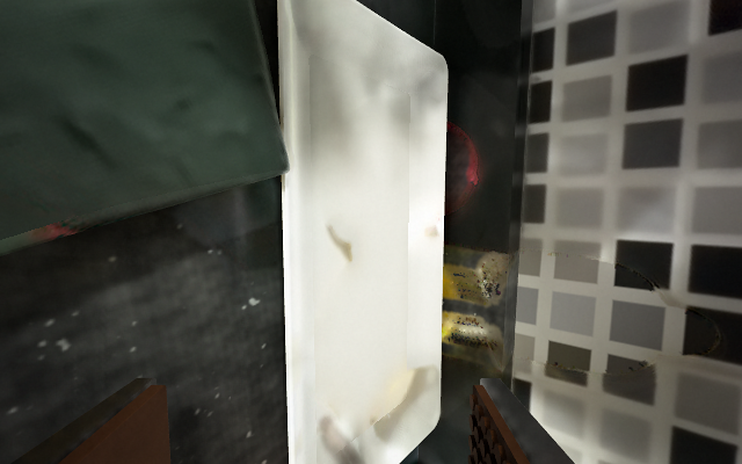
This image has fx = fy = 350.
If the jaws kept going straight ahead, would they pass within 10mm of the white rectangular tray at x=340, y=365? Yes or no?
no
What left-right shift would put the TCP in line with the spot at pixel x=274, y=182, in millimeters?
30mm left
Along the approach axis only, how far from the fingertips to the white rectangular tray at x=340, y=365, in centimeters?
9cm
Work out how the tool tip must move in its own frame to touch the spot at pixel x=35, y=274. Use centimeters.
8cm left, 3cm up and 1cm forward
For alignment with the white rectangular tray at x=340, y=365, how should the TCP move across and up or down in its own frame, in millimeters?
4mm left and 36mm down
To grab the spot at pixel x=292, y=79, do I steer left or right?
left
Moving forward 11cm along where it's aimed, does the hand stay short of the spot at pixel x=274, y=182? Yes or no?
no
